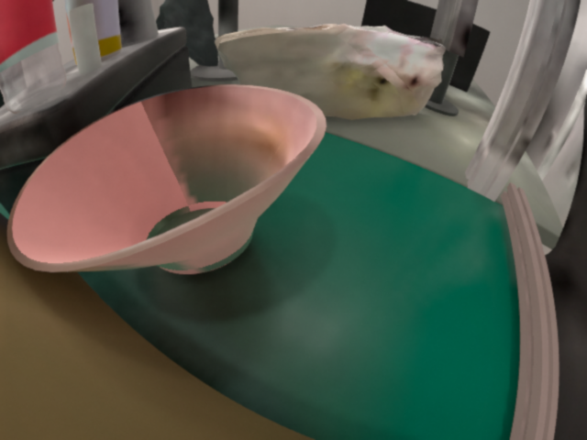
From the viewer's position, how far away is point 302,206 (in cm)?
23.2

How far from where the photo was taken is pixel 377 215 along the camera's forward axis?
0.23 metres

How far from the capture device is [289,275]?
184mm

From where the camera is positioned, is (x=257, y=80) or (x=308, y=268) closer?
(x=308, y=268)

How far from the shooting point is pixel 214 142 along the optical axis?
16.4cm

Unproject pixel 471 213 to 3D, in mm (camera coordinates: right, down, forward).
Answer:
(205, -8, 249)

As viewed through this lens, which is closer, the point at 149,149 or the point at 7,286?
the point at 7,286

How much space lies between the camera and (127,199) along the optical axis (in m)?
0.15

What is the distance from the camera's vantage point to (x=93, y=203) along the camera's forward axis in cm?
12.7

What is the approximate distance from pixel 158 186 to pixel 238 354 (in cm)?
12.9

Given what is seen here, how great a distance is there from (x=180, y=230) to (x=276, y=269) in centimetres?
13.0

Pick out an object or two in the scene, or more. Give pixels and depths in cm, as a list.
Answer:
- off-white bag (287, 60): 26.8 cm
- pale tube (83, 25): 11.2 cm
- pink flared container (215, 176): 18.6 cm

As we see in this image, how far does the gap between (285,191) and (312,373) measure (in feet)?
0.53

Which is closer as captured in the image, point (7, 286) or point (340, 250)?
point (7, 286)

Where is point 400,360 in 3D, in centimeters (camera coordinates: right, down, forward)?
(7.0, 9.3, 14.4)

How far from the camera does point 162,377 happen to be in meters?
0.08

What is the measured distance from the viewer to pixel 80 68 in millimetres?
136

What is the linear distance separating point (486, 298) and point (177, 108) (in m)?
0.28
